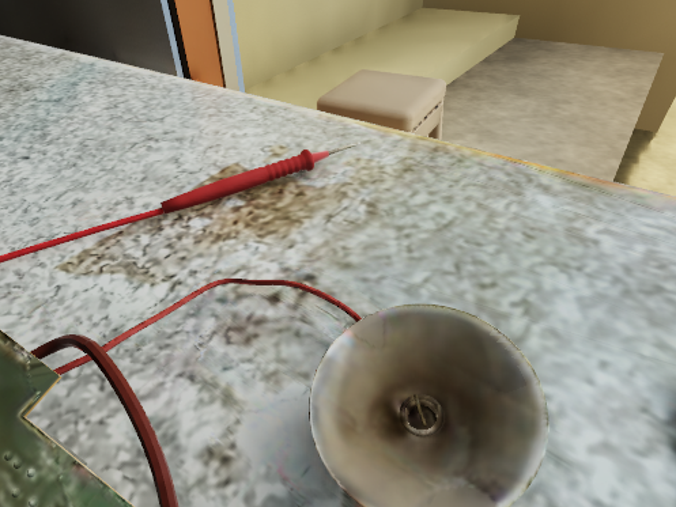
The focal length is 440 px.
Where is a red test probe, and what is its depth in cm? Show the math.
Location: (310, 159)
Edge pixels: (163, 211), (357, 142)
Apparent size = √((357 - 163)² + (211 - 142)²) = 206 px
Actual size ≈ 12.5 cm
Distance = focal length × actual size / apparent size = 440 × 12.5 / 206 = 26.7 cm
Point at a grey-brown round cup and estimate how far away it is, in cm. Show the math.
Location: (445, 407)
Edge pixels: (349, 496), (508, 337)
Apparent size = √((508 - 349)² + (496 - 337)²) = 225 px
Actual size ≈ 5.8 cm
Distance = focal length × actual size / apparent size = 440 × 5.8 / 225 = 11.3 cm
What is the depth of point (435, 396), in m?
0.13
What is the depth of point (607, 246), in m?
0.20
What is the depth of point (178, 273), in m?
0.20
